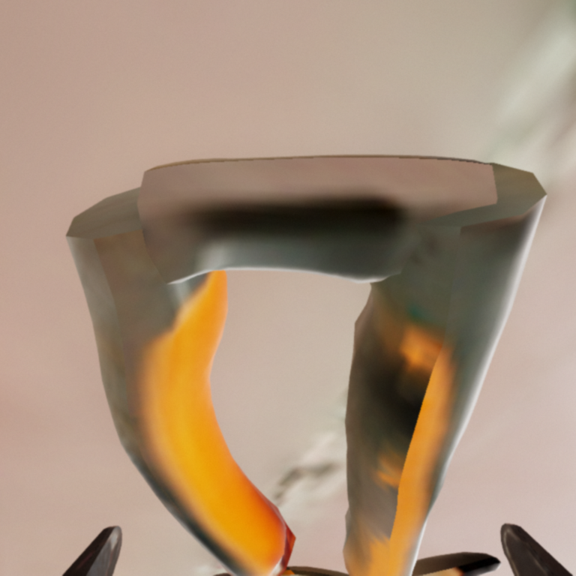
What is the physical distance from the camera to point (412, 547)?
0.290 feet

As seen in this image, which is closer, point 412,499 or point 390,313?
point 390,313

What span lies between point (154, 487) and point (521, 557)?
8.2 cm

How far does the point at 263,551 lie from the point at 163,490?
33mm

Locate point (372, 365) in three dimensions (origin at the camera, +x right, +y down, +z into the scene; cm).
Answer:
(1.4, 1.3, 6.3)

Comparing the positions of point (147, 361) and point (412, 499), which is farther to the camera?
point (412, 499)

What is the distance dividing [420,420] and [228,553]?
0.215 feet

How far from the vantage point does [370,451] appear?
0.073 meters

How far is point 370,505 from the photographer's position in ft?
0.277

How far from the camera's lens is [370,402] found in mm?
65

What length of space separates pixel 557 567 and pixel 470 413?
0.139ft

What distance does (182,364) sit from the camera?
61mm

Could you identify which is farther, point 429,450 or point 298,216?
point 429,450

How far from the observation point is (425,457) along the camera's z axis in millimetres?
68

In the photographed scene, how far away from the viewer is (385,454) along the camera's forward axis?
0.233 feet

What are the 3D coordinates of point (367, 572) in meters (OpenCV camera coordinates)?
(0.020, 0.071, 0.097)

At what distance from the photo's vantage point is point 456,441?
0.069 meters
